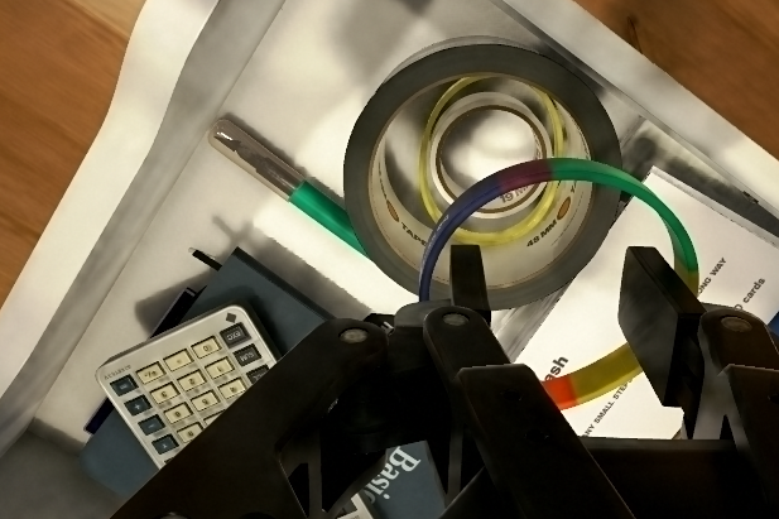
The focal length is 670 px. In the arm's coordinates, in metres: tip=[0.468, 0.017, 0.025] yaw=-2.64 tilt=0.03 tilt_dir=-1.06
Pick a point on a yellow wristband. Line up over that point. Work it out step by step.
Yellow wristband: at (474, 236)
Where the gripper would land: (499, 160)
Error right in the image ≈ -0.010 m
Error up in the image ≈ -0.032 m
Image right, in the arm's axes = (cos(yaw), sin(yaw)) = (cos(-2.64), sin(-2.64)) = (-0.877, -0.481)
Image up, in the arm's axes = (-sin(yaw), cos(yaw)) = (0.481, -0.877)
Move = error right * image right + error up * image up = -0.010 * (-0.877, -0.481) + (-0.032) * (0.481, -0.877) = (-0.007, 0.033) m
Target = tip + move = (0.468, 0.017) + (-0.007, 0.033) = (0.461, 0.050) m
Distance to move = sqrt((-0.007)^2 + 0.033^2) = 0.034 m
Lined up already (within 0.02 m)? 0.034 >= 0.02, so no
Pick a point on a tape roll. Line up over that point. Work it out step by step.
Tape roll: at (542, 139)
Where the gripper would land: (499, 160)
Error right in the image ≈ 0.014 m
Error up in the image ≈ 0.014 m
Image right, in the arm's axes = (cos(yaw), sin(yaw)) = (cos(-2.64), sin(-2.64)) = (-0.877, -0.481)
Image up, in the arm's axes = (-sin(yaw), cos(yaw)) = (0.481, -0.877)
Move = error right * image right + error up * image up = 0.014 * (-0.877, -0.481) + 0.014 * (0.481, -0.877) = (-0.006, -0.019) m
Target = tip + move = (0.468, 0.017) + (-0.006, -0.019) = (0.462, -0.002) m
Distance to move = sqrt((-0.006)^2 + (-0.019)^2) = 0.01992 m
Lined up already (within 0.02 m)? 0.01992 < 0.02, so yes
